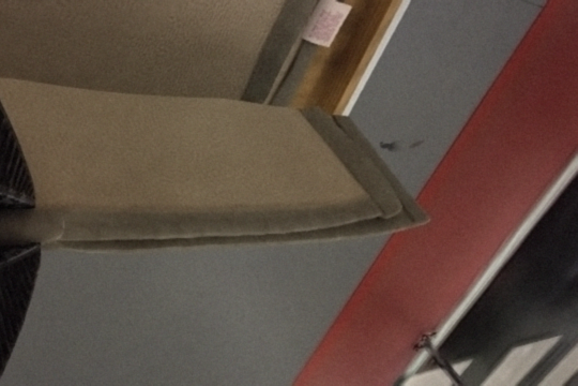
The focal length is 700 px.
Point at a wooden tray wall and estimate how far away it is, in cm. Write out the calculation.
Position in the image: (349, 78)
Endpoints: (344, 47), (370, 60)
Apparent span = sqrt((370 - 344)**2 + (60 - 47)**2) = 29 px
Real span ~ 1.9 cm
Depth = focal length * real span / apparent span = 700 * 1.9 / 29 = 45.9 cm
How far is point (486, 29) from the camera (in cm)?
187.2
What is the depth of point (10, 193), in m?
0.175
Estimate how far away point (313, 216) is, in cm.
30.3
